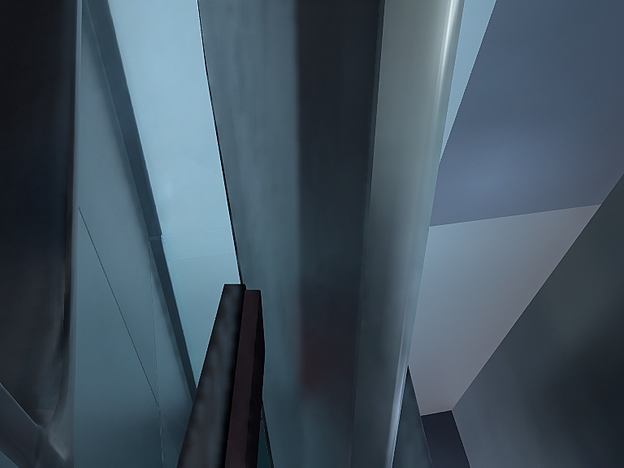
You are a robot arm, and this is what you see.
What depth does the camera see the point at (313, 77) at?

Approximately 2.4 inches.

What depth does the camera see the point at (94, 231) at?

Approximately 43.9 inches.

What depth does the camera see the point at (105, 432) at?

Approximately 38.6 inches.

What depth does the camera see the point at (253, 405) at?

Approximately 4.2 inches.

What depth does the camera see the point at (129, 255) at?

Approximately 61.3 inches.

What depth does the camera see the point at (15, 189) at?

Approximately 14.6 inches.

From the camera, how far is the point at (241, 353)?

Close to 4.3 inches.

